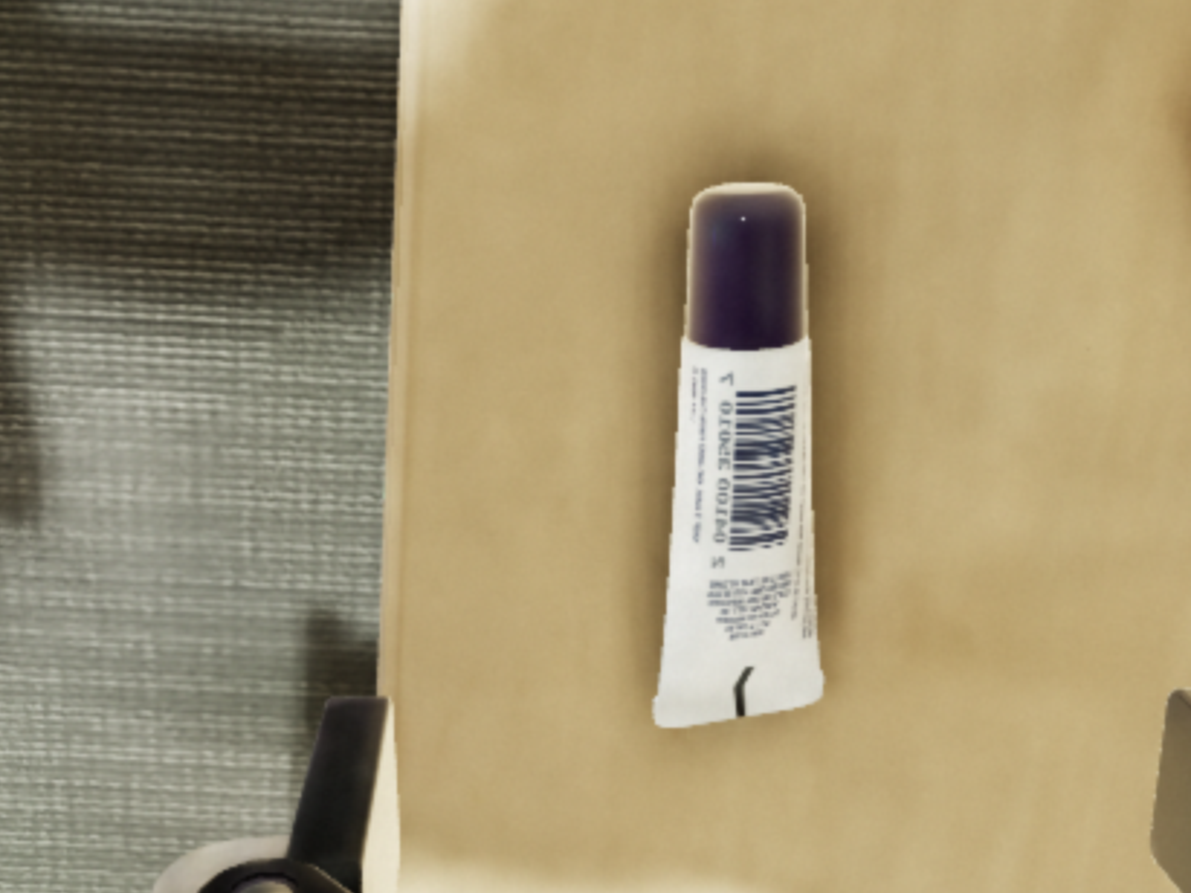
How broad is the white tube at (754,532)? (in m) The white tube at (754,532): about 0.021 m.
